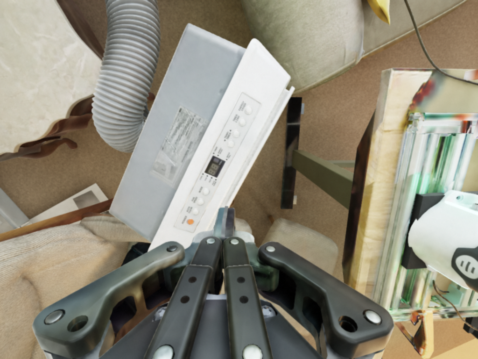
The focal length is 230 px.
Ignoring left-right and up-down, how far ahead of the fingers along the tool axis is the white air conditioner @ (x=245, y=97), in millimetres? 312 mm.
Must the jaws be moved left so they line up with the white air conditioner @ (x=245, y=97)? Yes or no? No.
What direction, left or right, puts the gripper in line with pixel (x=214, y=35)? Left.
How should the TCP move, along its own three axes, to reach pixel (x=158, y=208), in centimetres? Left by 16.5 cm, down by 14.8 cm, forward by 29.5 cm.
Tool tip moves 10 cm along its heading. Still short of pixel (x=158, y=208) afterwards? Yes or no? Yes.
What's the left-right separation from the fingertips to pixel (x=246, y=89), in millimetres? Right by 23 mm.
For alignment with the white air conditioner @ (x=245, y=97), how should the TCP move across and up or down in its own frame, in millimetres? Right by 21 mm, up by 78 mm.
